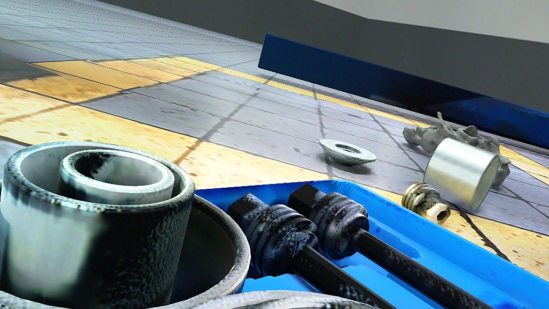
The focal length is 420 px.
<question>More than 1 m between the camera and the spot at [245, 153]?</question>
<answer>nope</answer>
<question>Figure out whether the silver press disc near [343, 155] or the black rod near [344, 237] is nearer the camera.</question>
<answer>the black rod</answer>
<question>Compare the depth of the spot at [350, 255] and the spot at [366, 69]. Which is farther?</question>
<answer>the spot at [366, 69]</answer>
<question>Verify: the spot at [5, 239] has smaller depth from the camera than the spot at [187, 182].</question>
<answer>yep</answer>
